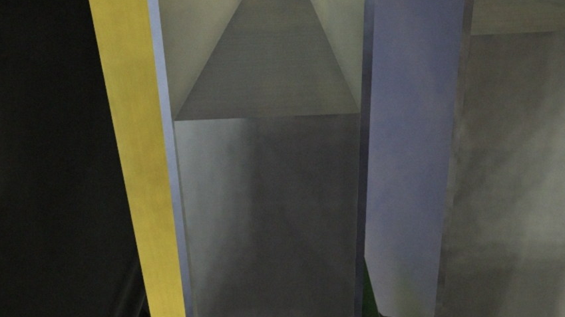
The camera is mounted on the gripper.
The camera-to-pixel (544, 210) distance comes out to 10.8 centimeters.
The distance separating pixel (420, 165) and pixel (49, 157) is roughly 67.8 centimeters.
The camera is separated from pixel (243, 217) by 9.5 centimeters.
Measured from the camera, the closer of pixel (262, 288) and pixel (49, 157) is pixel (262, 288).
